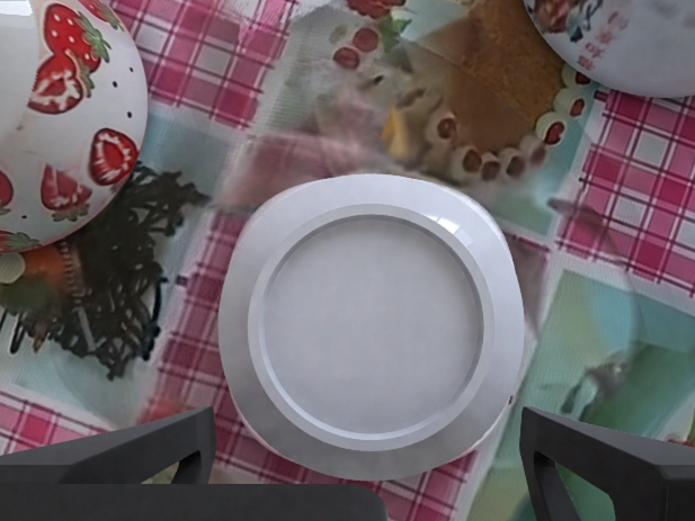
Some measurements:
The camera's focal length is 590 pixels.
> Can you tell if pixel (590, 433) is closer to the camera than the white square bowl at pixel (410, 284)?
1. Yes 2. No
1
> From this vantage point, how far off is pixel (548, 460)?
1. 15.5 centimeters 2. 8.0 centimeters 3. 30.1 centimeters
1
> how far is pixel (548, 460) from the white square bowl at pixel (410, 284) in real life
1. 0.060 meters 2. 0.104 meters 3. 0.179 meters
1
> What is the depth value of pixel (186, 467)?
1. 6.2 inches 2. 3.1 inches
1
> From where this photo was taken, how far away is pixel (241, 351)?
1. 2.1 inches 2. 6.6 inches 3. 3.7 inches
2
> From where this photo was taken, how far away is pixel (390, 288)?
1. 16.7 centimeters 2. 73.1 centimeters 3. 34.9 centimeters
1
